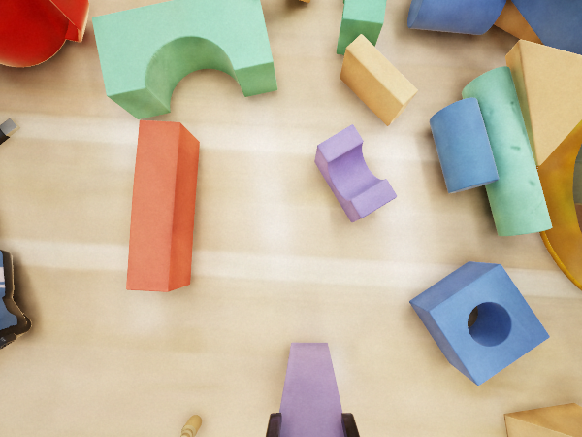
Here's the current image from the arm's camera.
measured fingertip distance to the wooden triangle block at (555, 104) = 29.9 cm.
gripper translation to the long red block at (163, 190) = Left: 12.6 cm; up: 14.9 cm; forward: 6.6 cm.
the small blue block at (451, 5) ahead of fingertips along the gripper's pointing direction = 7.4 cm.
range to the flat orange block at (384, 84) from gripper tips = 26.3 cm.
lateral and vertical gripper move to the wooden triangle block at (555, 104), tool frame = Right: 20.0 cm; up: 21.6 cm.
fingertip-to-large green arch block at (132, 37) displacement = Left: 15.7 cm; up: 28.6 cm; forward: 6.7 cm.
